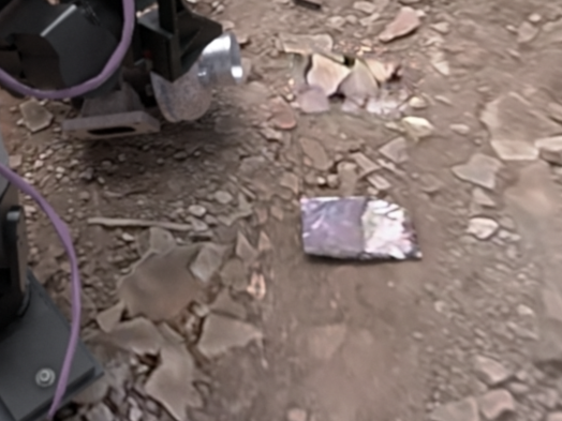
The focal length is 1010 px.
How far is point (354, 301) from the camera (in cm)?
101.0
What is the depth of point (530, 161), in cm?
109.4
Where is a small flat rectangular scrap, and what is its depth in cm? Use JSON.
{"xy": [336, 222], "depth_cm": 103.4}
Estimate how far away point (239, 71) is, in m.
1.068
